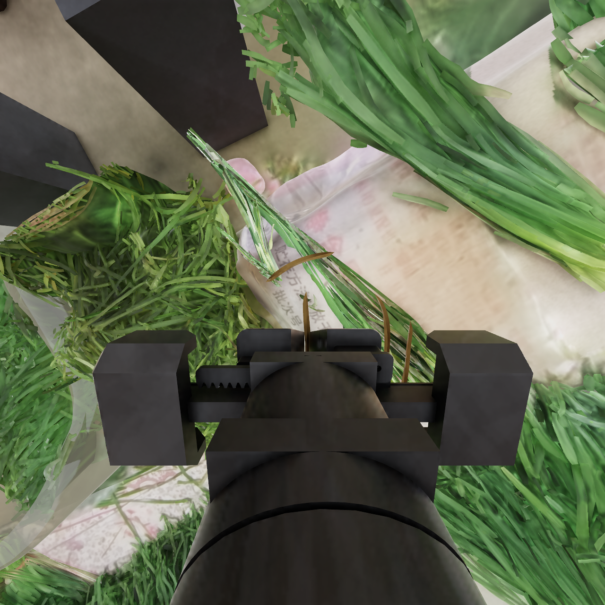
**Question:** depth from camera for point (164, 555)
**Answer:** 59.0 centimetres.

**Question:** depth from camera for point (433, 348)
**Answer:** 10.5 centimetres.

**Question:** depth from camera for point (105, 268)
**Answer:** 36.1 centimetres.

**Question:** depth from camera for point (348, 56)
**Answer:** 18.9 centimetres.

